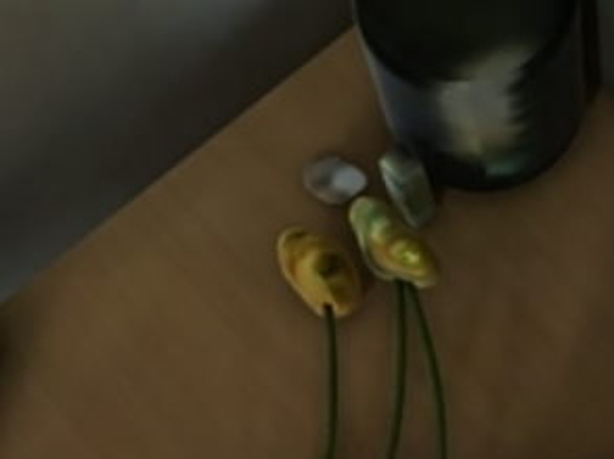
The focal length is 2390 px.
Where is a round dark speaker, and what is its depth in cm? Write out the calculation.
Location: (453, 47)
Endpoints: (373, 73), (580, 11)
Apparent span = sqrt((580 - 373)**2 + (73 - 11)**2) = 216 px
Physical span ~ 10.8 cm
Depth = focal length * physical span / apparent span = 2390 * 10.8 / 216 = 119.5 cm
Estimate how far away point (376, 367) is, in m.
1.255
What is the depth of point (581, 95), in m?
1.281
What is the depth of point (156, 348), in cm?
126.6
